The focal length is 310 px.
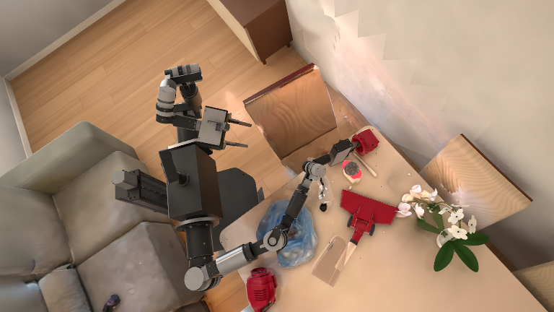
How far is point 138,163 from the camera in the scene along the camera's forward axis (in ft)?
8.254

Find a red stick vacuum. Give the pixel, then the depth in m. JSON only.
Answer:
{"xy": [380, 214], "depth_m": 1.378}

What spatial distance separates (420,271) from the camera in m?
1.299

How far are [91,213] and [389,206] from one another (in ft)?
6.398

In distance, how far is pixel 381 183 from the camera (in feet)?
4.782

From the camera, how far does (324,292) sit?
4.436ft

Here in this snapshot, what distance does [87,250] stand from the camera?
208.8 cm

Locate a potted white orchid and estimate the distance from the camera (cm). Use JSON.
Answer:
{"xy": [454, 238], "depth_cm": 120.8}

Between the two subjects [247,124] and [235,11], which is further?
[235,11]

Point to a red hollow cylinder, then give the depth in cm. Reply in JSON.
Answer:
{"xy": [365, 137], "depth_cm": 147.0}

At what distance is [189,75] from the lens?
1304 millimetres

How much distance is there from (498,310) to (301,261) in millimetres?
774

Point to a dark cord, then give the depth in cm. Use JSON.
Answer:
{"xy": [325, 190], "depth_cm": 147.3}

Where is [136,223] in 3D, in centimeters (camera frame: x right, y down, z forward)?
(-93.4, 44.9, 207.4)

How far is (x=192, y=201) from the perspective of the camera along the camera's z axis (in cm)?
141.2

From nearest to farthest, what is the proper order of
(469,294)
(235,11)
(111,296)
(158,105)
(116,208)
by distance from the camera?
(158,105), (469,294), (111,296), (116,208), (235,11)

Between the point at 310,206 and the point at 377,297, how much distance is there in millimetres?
475

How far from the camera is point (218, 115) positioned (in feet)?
3.650

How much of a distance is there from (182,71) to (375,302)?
1261 mm

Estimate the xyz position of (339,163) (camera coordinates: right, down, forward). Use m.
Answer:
(0.307, 0.037, 1.533)
